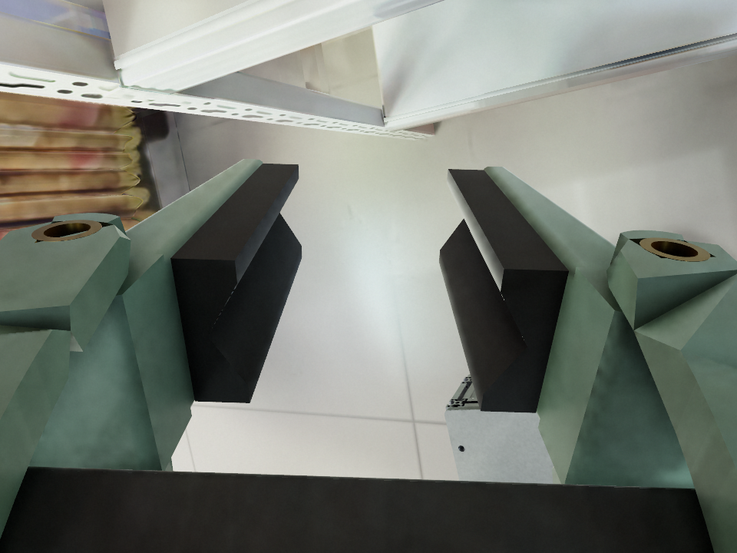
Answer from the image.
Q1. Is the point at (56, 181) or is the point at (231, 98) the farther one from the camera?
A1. point at (56, 181)

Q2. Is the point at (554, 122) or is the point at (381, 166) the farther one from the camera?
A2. point at (381, 166)

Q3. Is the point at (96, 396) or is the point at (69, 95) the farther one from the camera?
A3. point at (69, 95)

